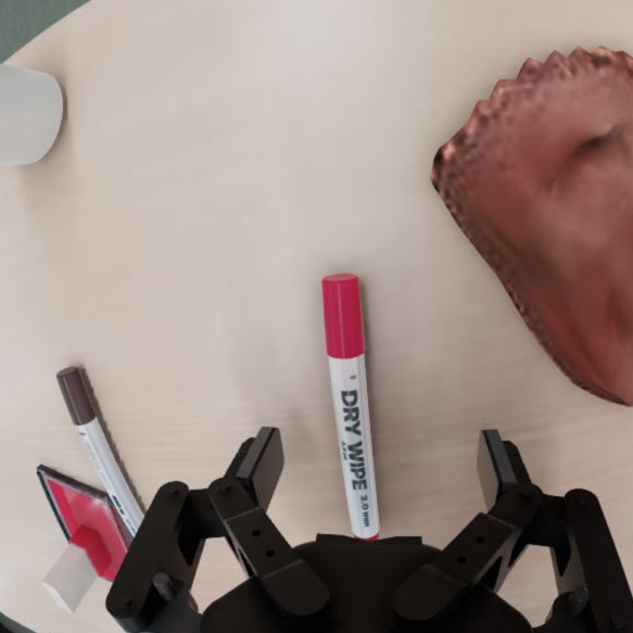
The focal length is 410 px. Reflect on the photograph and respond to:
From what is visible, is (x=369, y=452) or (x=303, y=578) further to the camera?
(x=369, y=452)

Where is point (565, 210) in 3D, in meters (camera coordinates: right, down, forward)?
(0.090, -0.039, 0.125)

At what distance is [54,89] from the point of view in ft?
0.534

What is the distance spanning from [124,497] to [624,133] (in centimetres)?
33.9

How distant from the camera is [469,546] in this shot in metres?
0.090

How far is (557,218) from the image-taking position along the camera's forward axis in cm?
12.5

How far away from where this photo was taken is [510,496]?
0.110 meters

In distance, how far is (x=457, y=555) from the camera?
8.8 centimetres

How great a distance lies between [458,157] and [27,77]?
0.210m

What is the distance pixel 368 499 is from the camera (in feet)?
0.625

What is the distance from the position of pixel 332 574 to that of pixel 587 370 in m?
0.138

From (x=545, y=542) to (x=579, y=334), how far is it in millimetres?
84

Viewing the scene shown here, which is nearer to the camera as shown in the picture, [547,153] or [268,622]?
[268,622]

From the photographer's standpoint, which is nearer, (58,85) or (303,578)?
(303,578)

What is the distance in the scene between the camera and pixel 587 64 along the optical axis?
0.111m

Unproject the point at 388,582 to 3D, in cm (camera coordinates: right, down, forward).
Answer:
(1.5, 7.0, 8.9)

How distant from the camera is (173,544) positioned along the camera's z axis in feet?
0.357

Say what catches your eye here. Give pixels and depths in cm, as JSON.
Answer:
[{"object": "black capped marker", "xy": [95, 448], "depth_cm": 21.9}, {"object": "red capped marker", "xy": [358, 485], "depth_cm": 18.7}]
